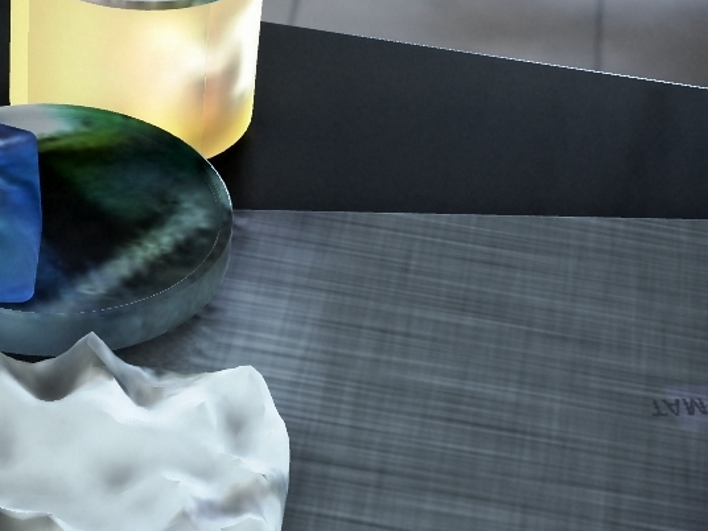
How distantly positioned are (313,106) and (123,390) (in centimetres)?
18.8

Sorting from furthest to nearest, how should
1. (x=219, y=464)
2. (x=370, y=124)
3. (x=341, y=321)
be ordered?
(x=370, y=124)
(x=341, y=321)
(x=219, y=464)

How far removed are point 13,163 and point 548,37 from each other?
5.270 ft

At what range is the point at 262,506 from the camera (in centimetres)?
52.8

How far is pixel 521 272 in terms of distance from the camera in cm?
65.0

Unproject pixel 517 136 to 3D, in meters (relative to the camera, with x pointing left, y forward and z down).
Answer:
(-0.053, 0.723, -0.042)

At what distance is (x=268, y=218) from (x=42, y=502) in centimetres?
15.5

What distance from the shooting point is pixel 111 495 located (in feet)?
1.75

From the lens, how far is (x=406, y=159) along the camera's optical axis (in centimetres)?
70.6

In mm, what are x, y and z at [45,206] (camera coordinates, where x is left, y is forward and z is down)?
(89, 634, -17)

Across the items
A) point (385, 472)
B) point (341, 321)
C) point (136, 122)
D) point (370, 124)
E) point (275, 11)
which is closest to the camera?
point (385, 472)

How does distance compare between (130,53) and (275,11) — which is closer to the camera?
(130,53)

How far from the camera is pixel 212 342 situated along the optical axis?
61.0 cm

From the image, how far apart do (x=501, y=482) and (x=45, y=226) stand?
15.2 cm

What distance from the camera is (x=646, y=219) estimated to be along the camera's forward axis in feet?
2.23

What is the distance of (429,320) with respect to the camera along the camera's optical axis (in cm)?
62.8

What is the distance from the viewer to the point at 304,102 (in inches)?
28.58

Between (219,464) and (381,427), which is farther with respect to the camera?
(381,427)

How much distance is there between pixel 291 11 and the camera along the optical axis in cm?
219.6

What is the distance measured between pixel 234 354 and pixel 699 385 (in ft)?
0.43

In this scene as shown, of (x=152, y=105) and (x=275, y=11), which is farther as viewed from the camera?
(x=275, y=11)

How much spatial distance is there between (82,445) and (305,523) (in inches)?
2.42

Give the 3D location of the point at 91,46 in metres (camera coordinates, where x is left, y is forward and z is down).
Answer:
(0.079, 0.659, -0.066)
